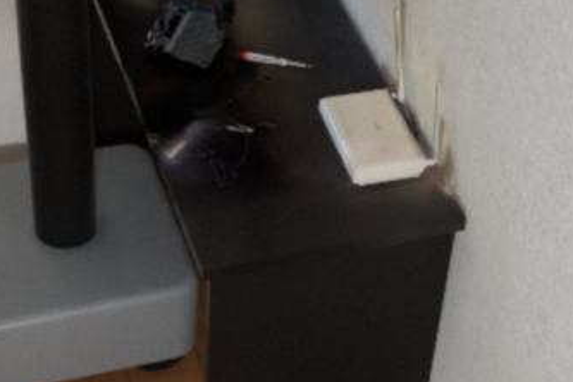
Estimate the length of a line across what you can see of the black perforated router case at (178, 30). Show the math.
True span ~ 12.4 cm
Endpoints: (156, 20), (218, 48)
Span in pixels = sqrt((218 - 156)**2 + (48 - 20)**2) = 68 px
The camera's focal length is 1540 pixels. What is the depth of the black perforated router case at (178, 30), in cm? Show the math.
Distance = focal length * true span / span in pixels = 1540 * 12.4 / 68 = 280.8 cm
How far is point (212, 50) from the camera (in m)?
2.83
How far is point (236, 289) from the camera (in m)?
2.48
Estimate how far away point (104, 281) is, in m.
3.06
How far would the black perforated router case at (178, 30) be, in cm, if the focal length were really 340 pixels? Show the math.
Distance = focal length * true span / span in pixels = 340 * 12.4 / 68 = 62.0 cm
